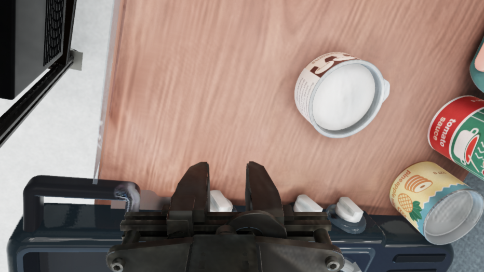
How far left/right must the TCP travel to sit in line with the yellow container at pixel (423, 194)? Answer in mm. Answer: 191 mm right
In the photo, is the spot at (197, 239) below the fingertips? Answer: Yes
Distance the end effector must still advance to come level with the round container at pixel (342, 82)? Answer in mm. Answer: 87 mm
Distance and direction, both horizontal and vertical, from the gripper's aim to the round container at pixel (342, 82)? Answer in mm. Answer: 91 mm right, then 39 mm up
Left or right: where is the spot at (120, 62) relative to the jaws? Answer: Left
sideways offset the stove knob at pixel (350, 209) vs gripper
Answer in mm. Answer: 122 mm right
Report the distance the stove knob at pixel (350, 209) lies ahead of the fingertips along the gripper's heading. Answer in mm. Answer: 102 mm
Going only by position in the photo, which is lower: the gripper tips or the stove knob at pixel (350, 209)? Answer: The stove knob at pixel (350, 209)
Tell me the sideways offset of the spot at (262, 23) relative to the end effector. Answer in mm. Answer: 26 mm right
